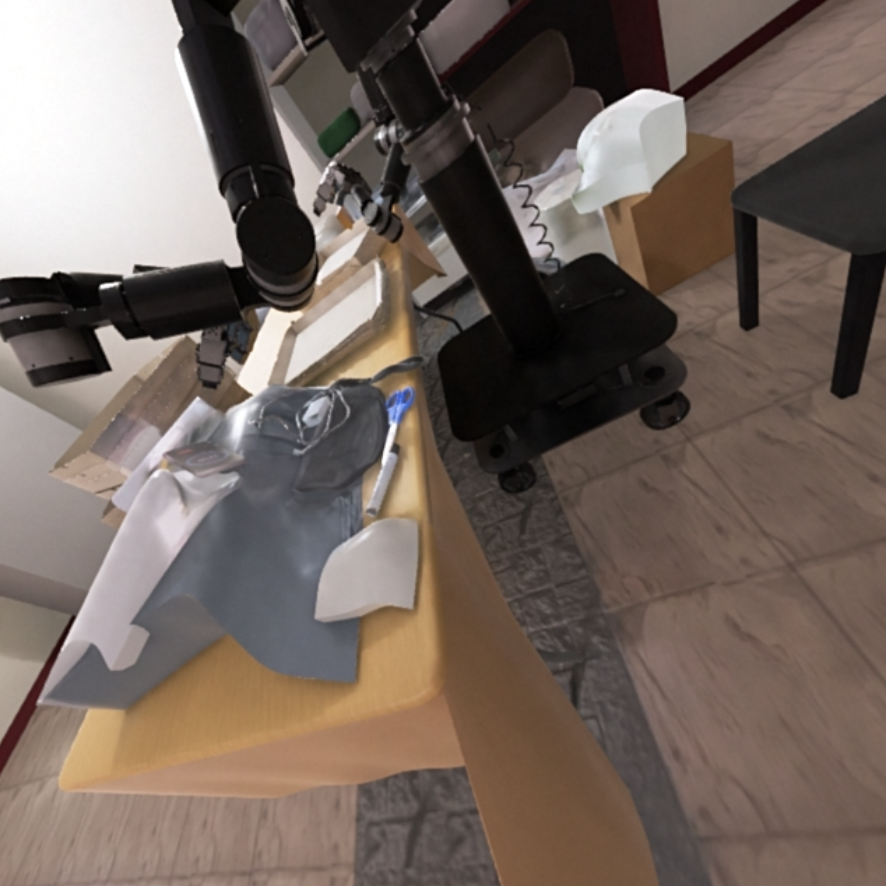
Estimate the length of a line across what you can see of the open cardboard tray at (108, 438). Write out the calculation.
True size: about 43.3 cm
Edges: (64, 480), (189, 337)
Apparent size = sqrt((189 - 64)^2 + (480 - 337)^2) = 190 px
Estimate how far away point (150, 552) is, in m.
0.56
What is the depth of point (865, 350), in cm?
86.6
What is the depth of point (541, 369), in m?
1.08
